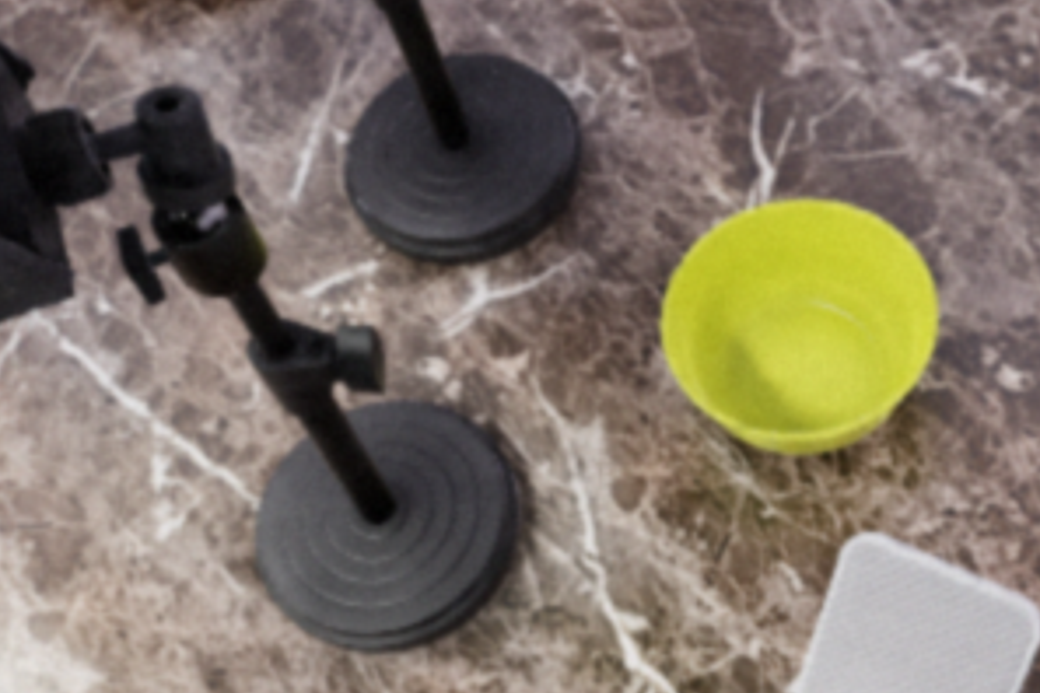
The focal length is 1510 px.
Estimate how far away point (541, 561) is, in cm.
64.1
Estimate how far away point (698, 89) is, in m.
0.727
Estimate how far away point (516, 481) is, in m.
0.656
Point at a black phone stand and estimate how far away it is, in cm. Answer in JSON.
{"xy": [512, 173], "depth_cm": 69.7}
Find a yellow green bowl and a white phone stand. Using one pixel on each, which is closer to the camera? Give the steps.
Yellow green bowl: at (751, 320), depth ~ 66.9 cm
White phone stand: at (926, 687), depth ~ 46.4 cm
Depths: 46.4 < 66.9
Closer to the camera: white phone stand
